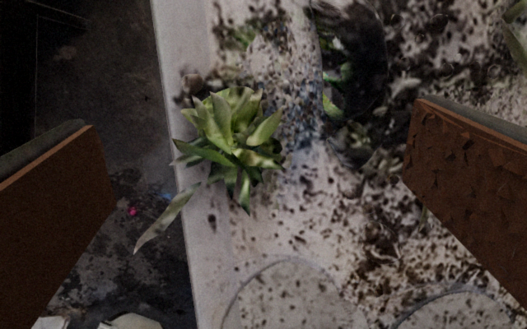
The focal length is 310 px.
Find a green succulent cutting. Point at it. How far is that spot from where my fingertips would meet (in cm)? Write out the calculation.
Where the fingertips would meet: pixel (258, 153), depth ≈ 8.9 cm
Green succulent cutting: pixel (243, 127), depth ≈ 17.6 cm
Ahead = object depth − fingertip depth = 17.6 − 8.9 = 8.7 cm
Right of the fingertips ≈ -1.0 cm
Down from the fingertips ≈ -1.8 cm
Total distance = √(ahead² + right² + down²) = √(8.7² + (-1.0)² + (-1.8)²) = 8.9 cm
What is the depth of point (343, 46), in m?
0.175
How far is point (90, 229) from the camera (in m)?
0.077
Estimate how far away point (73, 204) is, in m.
0.070
